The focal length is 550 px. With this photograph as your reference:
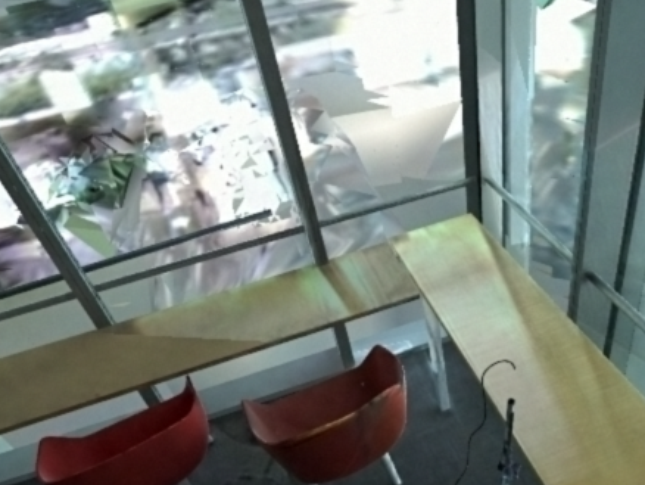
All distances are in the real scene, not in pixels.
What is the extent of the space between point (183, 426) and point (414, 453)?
1.09 meters

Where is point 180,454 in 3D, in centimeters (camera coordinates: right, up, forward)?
(-51.6, -78.2, 204.2)

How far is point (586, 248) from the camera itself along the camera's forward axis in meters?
1.86

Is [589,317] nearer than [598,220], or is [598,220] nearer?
[598,220]

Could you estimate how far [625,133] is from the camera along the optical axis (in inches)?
65.26

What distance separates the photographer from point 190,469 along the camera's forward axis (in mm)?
2139

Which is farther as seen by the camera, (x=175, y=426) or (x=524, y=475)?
(x=524, y=475)

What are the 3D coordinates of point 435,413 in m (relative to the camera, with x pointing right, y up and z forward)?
(0.562, -0.859, 2.645)

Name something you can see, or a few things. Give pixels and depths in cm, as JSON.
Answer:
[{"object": "chair", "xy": [136, 466], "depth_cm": 194.2}]

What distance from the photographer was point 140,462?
194.2 cm

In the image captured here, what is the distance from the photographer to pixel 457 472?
2.34m

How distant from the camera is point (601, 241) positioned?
186.1 centimetres

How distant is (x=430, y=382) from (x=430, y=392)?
7.2 cm

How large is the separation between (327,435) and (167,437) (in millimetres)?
581

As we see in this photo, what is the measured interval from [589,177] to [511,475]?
3.269 feet

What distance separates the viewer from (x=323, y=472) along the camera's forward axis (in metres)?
1.92

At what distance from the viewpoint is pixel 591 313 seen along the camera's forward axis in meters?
2.04

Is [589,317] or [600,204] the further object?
[589,317]
